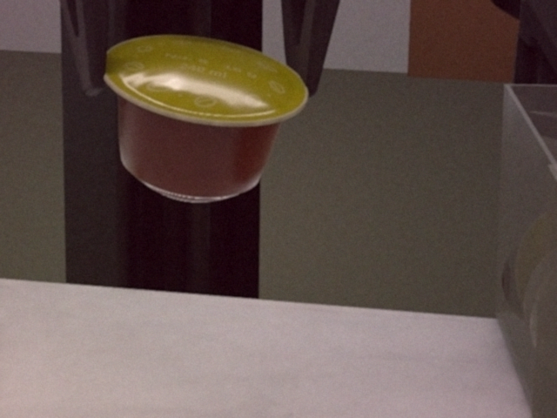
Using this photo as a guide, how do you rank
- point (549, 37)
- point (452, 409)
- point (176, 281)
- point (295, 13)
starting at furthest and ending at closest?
point (176, 281) → point (549, 37) → point (452, 409) → point (295, 13)

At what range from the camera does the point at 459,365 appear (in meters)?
0.694

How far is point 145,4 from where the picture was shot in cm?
106.1

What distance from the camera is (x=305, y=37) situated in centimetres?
48.2

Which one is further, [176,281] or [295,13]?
[176,281]

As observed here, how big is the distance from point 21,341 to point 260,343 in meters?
0.097

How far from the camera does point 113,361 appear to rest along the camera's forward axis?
2.268 feet

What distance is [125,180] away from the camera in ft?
3.623

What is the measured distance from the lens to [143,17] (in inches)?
41.84

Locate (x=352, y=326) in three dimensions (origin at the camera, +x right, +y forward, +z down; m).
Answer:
(0.031, 0.732, 0.049)

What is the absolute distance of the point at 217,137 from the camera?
0.459m

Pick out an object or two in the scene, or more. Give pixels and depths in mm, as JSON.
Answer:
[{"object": "brown pod", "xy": [197, 144], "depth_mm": 460}]

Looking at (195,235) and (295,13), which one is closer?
(295,13)

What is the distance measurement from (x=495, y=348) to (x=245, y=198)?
43.9 cm

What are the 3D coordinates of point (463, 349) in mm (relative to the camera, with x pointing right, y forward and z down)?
(75, 710, 57)

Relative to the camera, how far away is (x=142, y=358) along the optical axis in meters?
0.695

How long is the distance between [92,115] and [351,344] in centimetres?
45.4

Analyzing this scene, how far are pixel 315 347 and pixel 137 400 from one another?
0.288 feet
